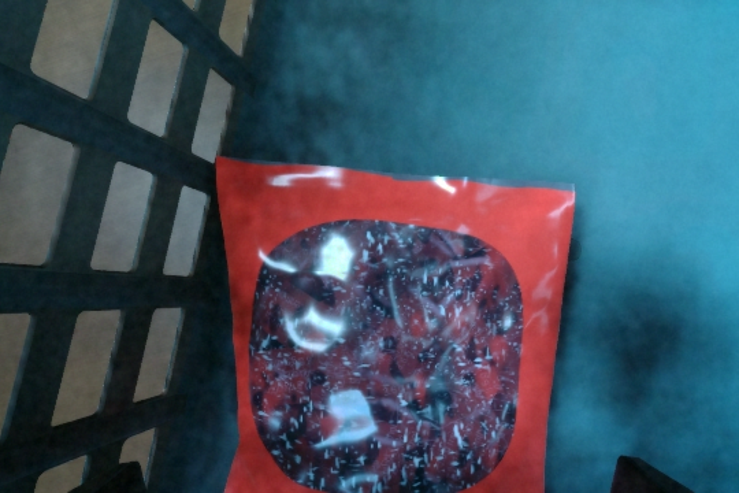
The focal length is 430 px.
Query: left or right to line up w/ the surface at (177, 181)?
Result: left
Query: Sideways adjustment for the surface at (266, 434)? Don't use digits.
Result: left by three centimetres
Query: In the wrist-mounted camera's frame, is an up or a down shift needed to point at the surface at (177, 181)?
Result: up
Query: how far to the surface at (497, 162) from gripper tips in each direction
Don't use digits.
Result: right by four centimetres, then up by six centimetres, then forward by eight centimetres
